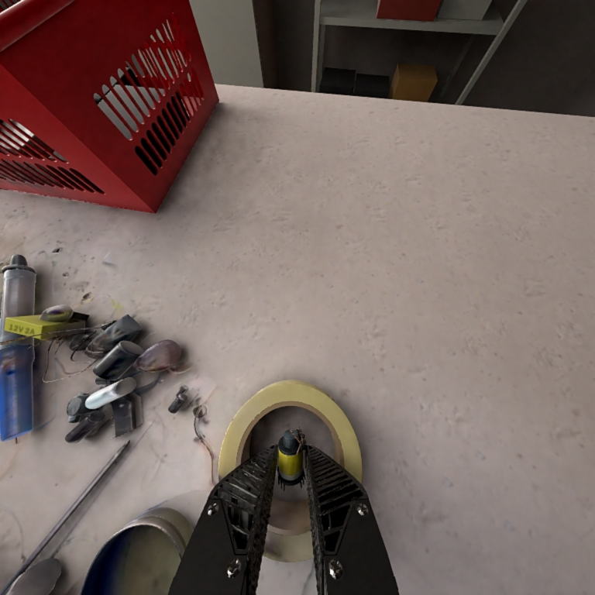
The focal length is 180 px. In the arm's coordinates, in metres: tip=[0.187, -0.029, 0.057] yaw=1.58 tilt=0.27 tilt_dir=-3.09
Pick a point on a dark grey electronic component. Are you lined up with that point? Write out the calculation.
Dark grey electronic component: pixel (122, 407)
Going straight down, the gripper lands at: (292, 442)
Error right in the image ≈ -0.142 m
Error up in the image ≈ 0.025 m
Image right, in the arm's axes = (cos(yaw), sin(yaw)) = (cos(1.58), sin(1.58)) = (-0.009, 1.000)
Image up, in the arm's axes = (-sin(yaw), cos(yaw)) = (-1.000, -0.009)
Move = error right · image right + error up · image up = -0.142 · (-0.009, 1.000) + 0.025 · (-1.000, -0.009) = (-0.024, -0.142) m
New position = tip + move = (0.187, -0.029) + (-0.024, -0.142) = (0.163, -0.171) m
Length of the move = √((-0.024)² + (-0.142)²) = 0.144 m
Lined up (within 0.02 m)? 0.144 ≥ 0.02, so no
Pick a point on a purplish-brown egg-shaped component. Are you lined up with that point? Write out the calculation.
Purplish-brown egg-shaped component: pixel (164, 354)
Going straight down, the gripper lands at: (292, 442)
Error right in the image ≈ -0.111 m
Error up in the image ≈ 0.068 m
Image right, in the arm's axes = (cos(yaw), sin(yaw)) = (cos(1.58), sin(1.58)) = (-0.009, 1.000)
Image up, in the arm's axes = (-sin(yaw), cos(yaw)) = (-1.000, -0.009)
Move = error right · image right + error up · image up = -0.111 · (-0.009, 1.000) + 0.068 · (-1.000, -0.009) = (-0.067, -0.112) m
New position = tip + move = (0.187, -0.029) + (-0.067, -0.112) = (0.120, -0.141) m
Length of the move = √((-0.067)² + (-0.112)²) = 0.131 m
Lined up (within 0.02 m)? 0.131 ≥ 0.02, so no
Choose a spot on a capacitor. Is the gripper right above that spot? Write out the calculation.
Capacitor: pixel (111, 362)
Going straight down, the gripper lands at: (292, 442)
Error right in the image ≈ -0.148 m
Error up in the image ≈ 0.060 m
Image right, in the arm's axes = (cos(yaw), sin(yaw)) = (cos(1.58), sin(1.58)) = (-0.009, 1.000)
Image up, in the arm's axes = (-sin(yaw), cos(yaw)) = (-1.000, -0.009)
Move = error right · image right + error up · image up = -0.148 · (-0.009, 1.000) + 0.060 · (-1.000, -0.009) = (-0.059, -0.149) m
New position = tip + move = (0.187, -0.029) + (-0.059, -0.149) = (0.128, -0.178) m
Length of the move = √((-0.059)² + (-0.149)²) = 0.160 m
Lined up (within 0.02 m)? 0.160 ≥ 0.02, so no
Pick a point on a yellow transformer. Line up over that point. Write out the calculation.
Yellow transformer: pixel (56, 323)
Going straight down, the gripper lands at: (292, 442)
Error right in the image ≈ -0.205 m
Error up in the image ≈ 0.093 m
Image right, in the arm's axes = (cos(yaw), sin(yaw)) = (cos(1.58), sin(1.58)) = (-0.009, 1.000)
Image up, in the arm's axes = (-sin(yaw), cos(yaw)) = (-1.000, -0.009)
Move = error right · image right + error up · image up = -0.205 · (-0.009, 1.000) + 0.093 · (-1.000, -0.009) = (-0.091, -0.206) m
New position = tip + move = (0.187, -0.029) + (-0.091, -0.206) = (0.096, -0.235) m
Length of the move = √((-0.091)² + (-0.206)²) = 0.225 m
Lined up to begin with (within 0.02 m)? 0.225 ≥ 0.02, so no
